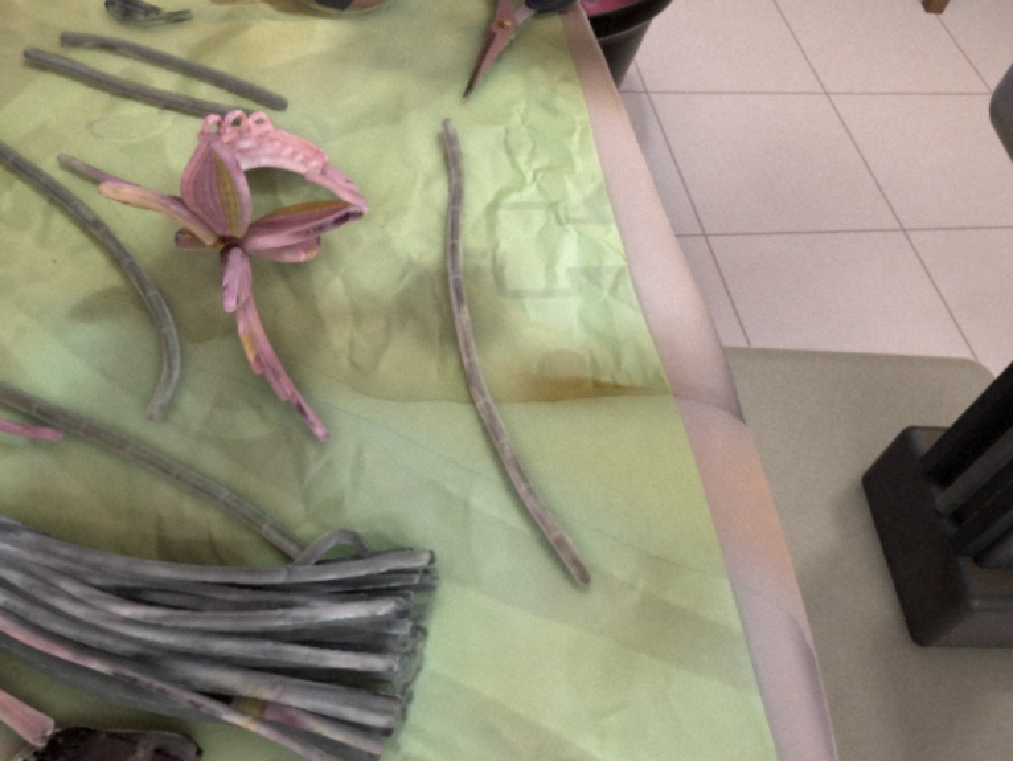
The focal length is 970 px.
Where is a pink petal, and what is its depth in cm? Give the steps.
Position in the image: (286, 150)
Endpoints: (210, 115), (367, 211)
Apparent size = sqrt((367 - 210)^2 + (211 - 115)^2) = 184 px
Physical size ≈ 10.2 cm
Distance from the camera = focal length * physical size / apparent size = 970 * 10.2 / 184 = 53.8 cm
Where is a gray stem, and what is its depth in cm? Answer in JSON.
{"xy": [165, 326], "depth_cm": 48.4}
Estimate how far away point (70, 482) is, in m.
0.44
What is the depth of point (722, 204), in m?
1.34
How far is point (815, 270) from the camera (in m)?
1.28
